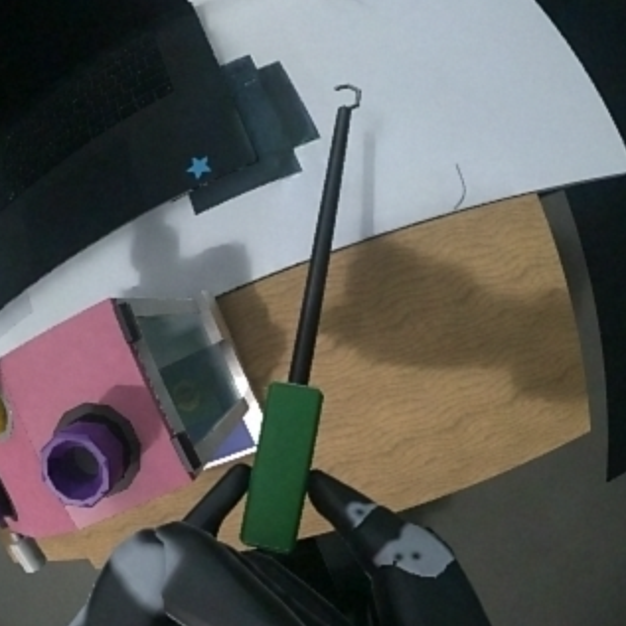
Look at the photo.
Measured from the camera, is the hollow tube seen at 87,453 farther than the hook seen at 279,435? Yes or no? yes
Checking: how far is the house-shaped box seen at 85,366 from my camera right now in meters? 0.156 m
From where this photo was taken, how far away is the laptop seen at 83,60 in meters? 0.305 m
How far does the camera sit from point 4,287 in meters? 0.313 m
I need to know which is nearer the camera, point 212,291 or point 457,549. point 212,291
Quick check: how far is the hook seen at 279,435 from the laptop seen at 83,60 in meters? 0.474 m
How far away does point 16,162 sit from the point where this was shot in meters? 0.310 m
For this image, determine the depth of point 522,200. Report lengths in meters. 0.302 m
